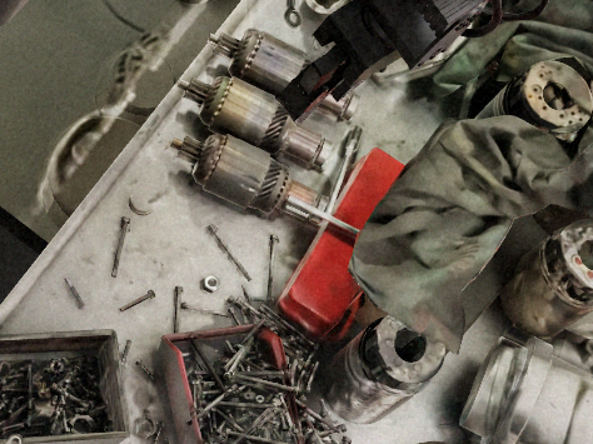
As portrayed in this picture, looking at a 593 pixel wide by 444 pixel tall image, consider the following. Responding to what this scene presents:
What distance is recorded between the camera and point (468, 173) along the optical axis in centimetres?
161.7

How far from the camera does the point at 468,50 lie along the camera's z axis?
1.78 m

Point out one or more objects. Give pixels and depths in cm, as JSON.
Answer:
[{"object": "dark grey metal cylinder", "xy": [358, 383], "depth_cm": 160.5}, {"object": "red metal box", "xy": [329, 257], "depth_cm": 168.3}, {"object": "grey starter motor", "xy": [563, 399], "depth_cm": 164.0}, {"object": "grey green cloth rag", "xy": [466, 215], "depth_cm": 162.1}]

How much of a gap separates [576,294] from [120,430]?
0.46m

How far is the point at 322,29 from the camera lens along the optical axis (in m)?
1.44

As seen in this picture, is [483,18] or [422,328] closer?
[422,328]

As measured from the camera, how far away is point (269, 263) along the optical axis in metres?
1.71

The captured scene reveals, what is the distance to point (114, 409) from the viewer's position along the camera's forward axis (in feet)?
5.12

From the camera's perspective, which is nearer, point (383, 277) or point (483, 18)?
point (383, 277)

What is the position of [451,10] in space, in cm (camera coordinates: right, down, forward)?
(11.6, -15.9, 133.3)

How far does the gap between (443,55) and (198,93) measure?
0.27 metres

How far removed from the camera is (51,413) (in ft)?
5.10

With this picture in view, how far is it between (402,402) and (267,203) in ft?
0.77

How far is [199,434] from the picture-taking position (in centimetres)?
154.9

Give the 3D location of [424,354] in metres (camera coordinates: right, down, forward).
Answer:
(0.115, 0.119, 1.580)

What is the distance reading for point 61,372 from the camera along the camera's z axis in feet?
5.17

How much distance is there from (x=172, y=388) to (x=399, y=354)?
8.34 inches
